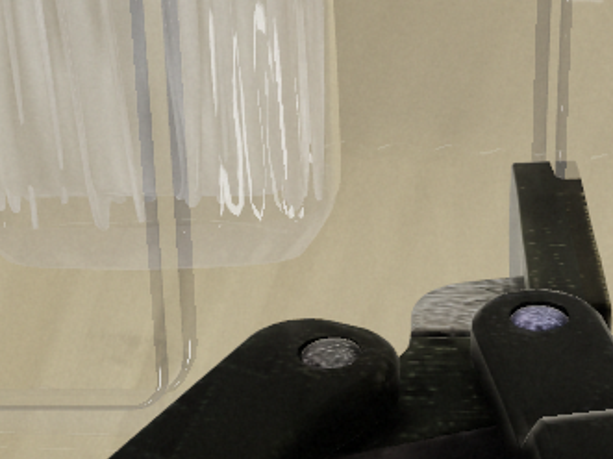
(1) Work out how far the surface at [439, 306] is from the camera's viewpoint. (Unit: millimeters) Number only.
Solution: 139
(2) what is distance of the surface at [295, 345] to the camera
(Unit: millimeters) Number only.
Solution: 123
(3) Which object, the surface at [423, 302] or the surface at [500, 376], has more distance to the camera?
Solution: surface at [423, 302]
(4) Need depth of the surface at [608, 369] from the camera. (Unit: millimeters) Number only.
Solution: 116
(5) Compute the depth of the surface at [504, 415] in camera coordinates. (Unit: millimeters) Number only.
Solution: 113
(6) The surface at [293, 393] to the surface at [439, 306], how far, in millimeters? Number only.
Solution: 28
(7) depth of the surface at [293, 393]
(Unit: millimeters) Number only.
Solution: 116
